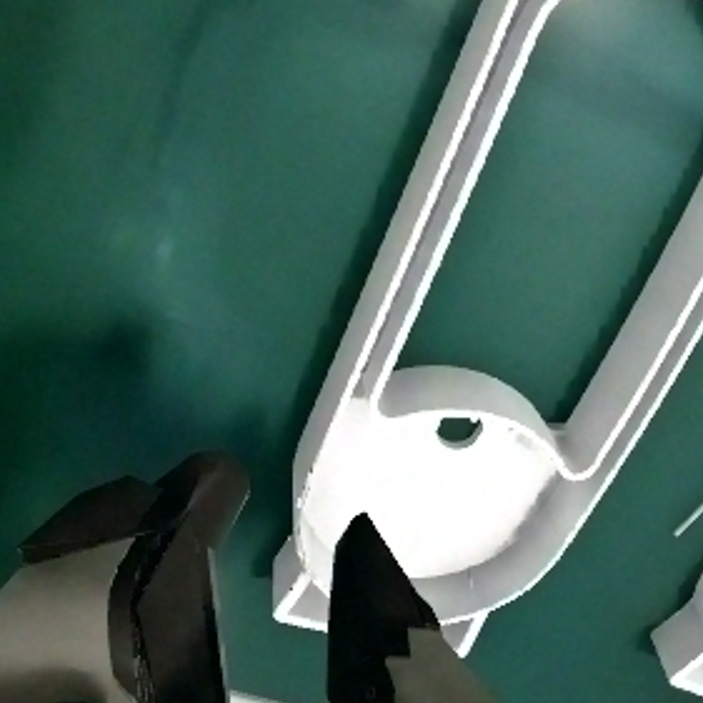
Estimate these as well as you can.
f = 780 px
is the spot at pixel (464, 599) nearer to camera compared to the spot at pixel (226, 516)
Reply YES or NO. NO
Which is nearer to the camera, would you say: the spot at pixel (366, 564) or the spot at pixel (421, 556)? The spot at pixel (366, 564) is nearer.
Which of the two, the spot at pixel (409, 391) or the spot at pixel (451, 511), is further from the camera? The spot at pixel (451, 511) is the farther one.
